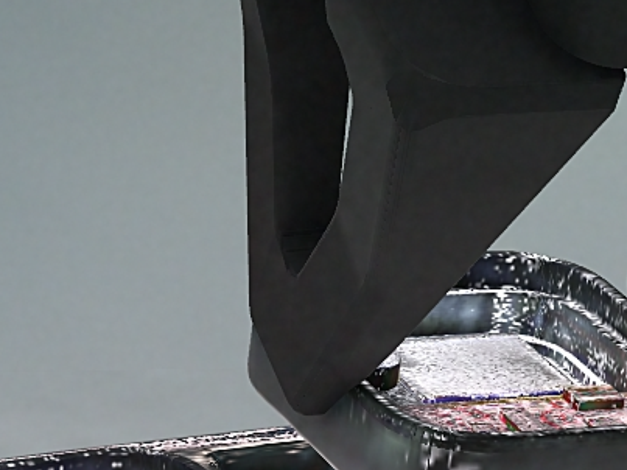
* **the spot at (x=352, y=206) to the spot at (x=245, y=455) straight line (meters):** 0.07
* **the spot at (x=282, y=189) camera distance (meters):** 0.58
* **the spot at (x=448, y=111) depth (from camera) (meters):** 0.51
* **the spot at (x=391, y=157) or the spot at (x=245, y=455) farther away:** spot at (x=245, y=455)
